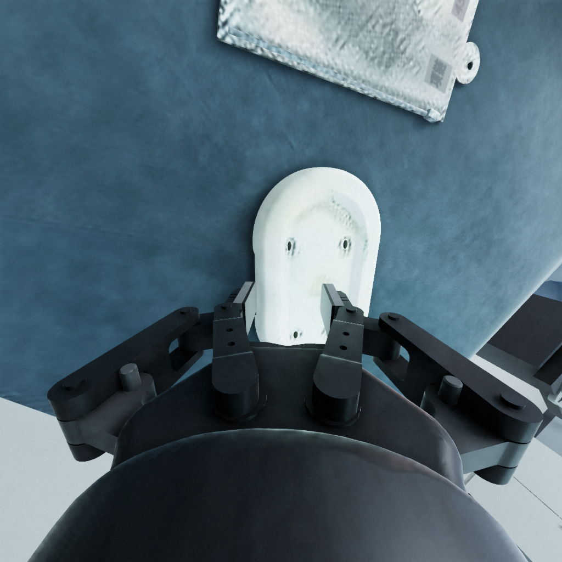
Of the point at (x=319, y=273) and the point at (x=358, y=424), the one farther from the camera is the point at (x=319, y=273).
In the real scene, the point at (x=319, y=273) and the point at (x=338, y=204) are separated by 0.053m, point to point.
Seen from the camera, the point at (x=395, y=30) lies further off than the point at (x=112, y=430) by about 0.090m.
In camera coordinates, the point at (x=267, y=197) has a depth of 0.157m.
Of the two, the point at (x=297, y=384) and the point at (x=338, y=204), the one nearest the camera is the point at (x=297, y=384).
